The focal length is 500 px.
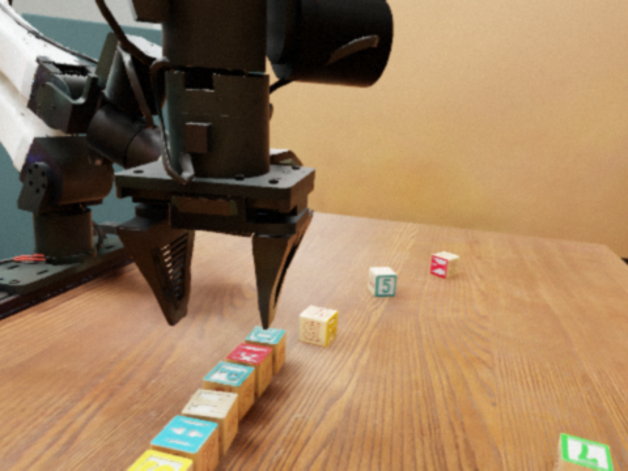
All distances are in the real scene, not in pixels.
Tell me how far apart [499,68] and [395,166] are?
0.917 ft

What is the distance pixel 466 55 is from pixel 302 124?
1.203ft

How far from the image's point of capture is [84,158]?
59.3cm

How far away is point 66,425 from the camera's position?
0.364 metres

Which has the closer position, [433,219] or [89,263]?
[89,263]

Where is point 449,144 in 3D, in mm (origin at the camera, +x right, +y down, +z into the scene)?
(281, -188, 1015)

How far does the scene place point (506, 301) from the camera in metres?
0.637

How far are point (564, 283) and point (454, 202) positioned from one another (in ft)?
1.172

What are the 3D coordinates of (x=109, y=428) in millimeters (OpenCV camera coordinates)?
(-144, 137, 363)

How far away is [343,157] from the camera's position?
42.65 inches

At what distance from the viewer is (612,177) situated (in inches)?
37.49

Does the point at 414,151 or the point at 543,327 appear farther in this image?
the point at 414,151

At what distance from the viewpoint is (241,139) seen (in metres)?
0.272

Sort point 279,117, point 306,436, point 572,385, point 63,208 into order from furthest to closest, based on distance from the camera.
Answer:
point 279,117 > point 63,208 > point 572,385 > point 306,436

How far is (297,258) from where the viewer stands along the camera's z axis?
2.557 feet

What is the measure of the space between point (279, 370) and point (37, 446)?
18.6 cm

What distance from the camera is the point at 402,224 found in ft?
3.458
